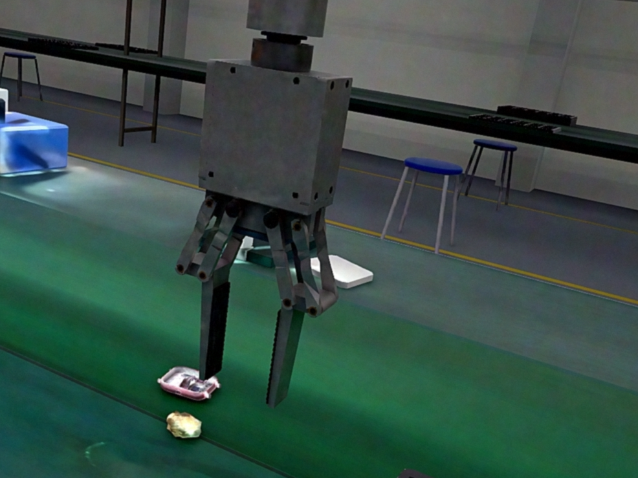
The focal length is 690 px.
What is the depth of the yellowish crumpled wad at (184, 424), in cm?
56.5
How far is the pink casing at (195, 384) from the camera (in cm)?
64.9
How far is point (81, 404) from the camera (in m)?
0.58
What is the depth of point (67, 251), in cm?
93.6
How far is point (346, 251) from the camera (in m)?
1.11
